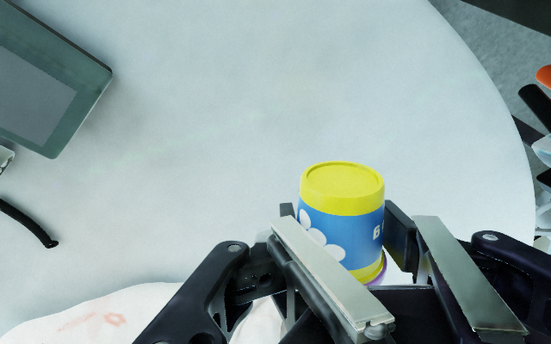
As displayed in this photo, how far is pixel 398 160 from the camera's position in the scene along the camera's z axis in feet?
0.72

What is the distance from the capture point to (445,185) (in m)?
0.24

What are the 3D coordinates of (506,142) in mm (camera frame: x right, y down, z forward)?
(167, -21, 223)

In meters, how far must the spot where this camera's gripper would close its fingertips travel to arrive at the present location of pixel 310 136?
0.06

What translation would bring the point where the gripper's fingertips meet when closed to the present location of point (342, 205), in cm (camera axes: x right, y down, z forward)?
(-0.4, -1.0, -4.3)

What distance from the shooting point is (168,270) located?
0.26m

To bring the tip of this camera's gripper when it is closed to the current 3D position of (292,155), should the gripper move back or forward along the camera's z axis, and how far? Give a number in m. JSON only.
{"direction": "forward", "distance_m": 0.037}

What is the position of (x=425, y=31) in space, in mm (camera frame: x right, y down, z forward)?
(82, -77, 169)

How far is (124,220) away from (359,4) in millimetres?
206

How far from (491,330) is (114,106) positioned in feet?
0.61

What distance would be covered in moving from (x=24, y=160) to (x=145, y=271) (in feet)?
0.41

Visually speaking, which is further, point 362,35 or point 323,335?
point 362,35

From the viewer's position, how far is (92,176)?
19.9 cm

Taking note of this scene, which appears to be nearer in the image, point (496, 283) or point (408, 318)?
point (408, 318)

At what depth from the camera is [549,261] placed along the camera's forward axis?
101 millimetres

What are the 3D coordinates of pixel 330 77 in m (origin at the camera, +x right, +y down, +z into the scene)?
(0.032, -0.054, 0.178)

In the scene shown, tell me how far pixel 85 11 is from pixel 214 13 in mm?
60

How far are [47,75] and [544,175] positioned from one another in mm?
345

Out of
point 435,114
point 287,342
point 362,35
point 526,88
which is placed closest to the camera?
point 287,342

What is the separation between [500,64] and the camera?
39.09 inches

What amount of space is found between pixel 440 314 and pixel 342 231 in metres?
0.05

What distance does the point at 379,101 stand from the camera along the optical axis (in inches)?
7.54

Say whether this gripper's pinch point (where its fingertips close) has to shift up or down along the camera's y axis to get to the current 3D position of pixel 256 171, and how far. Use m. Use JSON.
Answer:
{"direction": "up", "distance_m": 0.025}

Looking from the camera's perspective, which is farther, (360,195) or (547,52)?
(547,52)

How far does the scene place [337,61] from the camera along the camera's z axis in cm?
17.3

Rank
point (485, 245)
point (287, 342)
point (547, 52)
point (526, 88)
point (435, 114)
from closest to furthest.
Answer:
1. point (287, 342)
2. point (485, 245)
3. point (435, 114)
4. point (526, 88)
5. point (547, 52)

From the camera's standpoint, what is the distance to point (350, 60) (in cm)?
17.4
